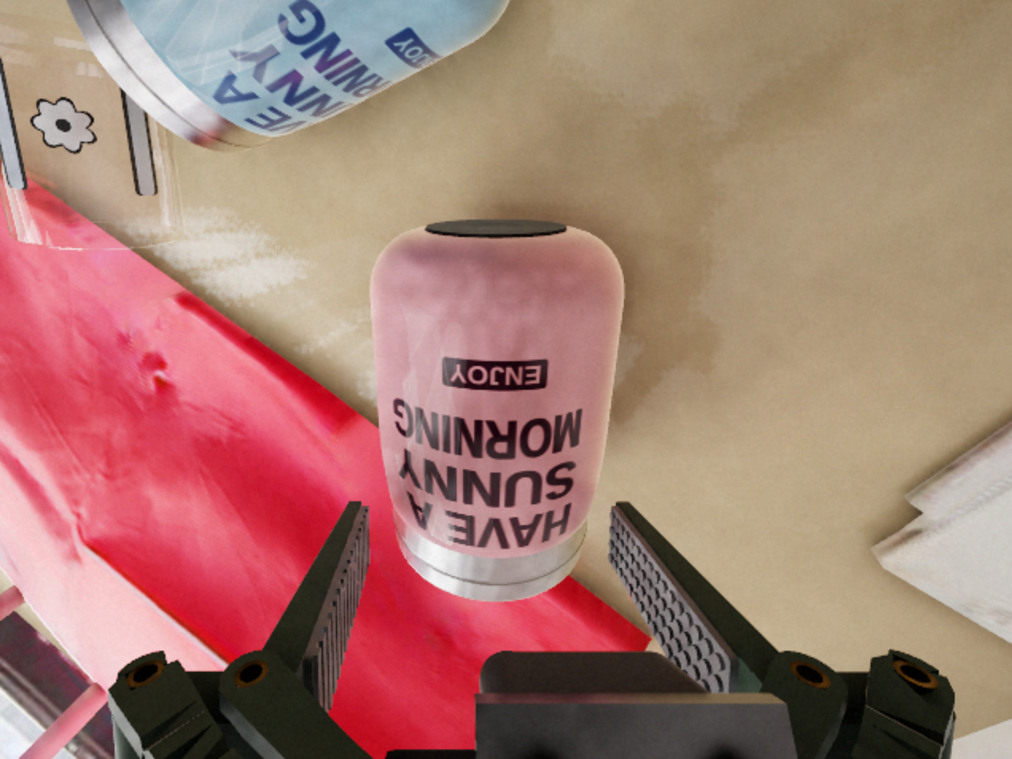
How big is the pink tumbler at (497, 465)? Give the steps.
True size ≈ 12.4 cm
Edges: (497, 219), (497, 601)
Size in the image = 601 - 219 = 382 px
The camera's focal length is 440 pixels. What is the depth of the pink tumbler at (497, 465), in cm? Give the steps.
Depth = focal length × true size / size in the image = 440 × 12.4 / 382 = 14.3 cm
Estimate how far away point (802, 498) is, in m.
0.181
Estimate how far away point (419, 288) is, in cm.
12.0
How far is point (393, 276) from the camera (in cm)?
12.7
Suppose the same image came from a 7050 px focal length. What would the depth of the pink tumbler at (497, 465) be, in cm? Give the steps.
Depth = focal length × true size / size in the image = 7050 × 12.4 / 382 = 228.8 cm
